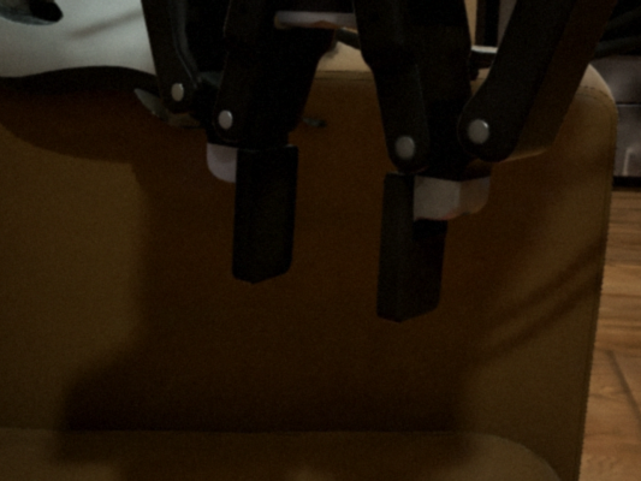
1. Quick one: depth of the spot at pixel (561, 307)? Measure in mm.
580 millimetres
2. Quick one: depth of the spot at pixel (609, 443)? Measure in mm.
1376 millimetres
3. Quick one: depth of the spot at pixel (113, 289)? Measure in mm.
628 millimetres
